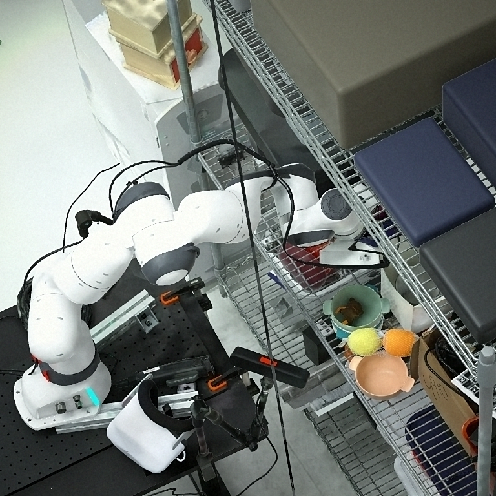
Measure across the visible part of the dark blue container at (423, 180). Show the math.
Real size: about 18.3 cm
Opposite edges: (386, 208), (460, 154)
Size in the image = sqrt((460 - 386)^2 + (208 - 154)^2) = 92 px
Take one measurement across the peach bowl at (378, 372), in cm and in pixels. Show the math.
Real size: about 12.4 cm
Opposite edges: (357, 385), (404, 362)
Size in the image = sqrt((404 - 357)^2 + (385 - 362)^2) = 52 px
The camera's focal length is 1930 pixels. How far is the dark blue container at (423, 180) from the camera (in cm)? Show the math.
Distance from the camera = focal length * real size / size in the image = 1930 * 18.3 / 92 = 383.9 cm
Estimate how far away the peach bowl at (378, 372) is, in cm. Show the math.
Distance from the camera = focal length * real size / size in the image = 1930 * 12.4 / 52 = 460.2 cm
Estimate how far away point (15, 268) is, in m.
5.597
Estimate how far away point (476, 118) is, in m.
3.625
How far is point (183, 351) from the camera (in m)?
4.476
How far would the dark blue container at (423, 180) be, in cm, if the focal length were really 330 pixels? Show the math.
Distance from the camera = focal length * real size / size in the image = 330 * 18.3 / 92 = 65.6 cm
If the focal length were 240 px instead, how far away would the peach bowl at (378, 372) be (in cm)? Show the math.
Distance from the camera = focal length * real size / size in the image = 240 * 12.4 / 52 = 57.2 cm
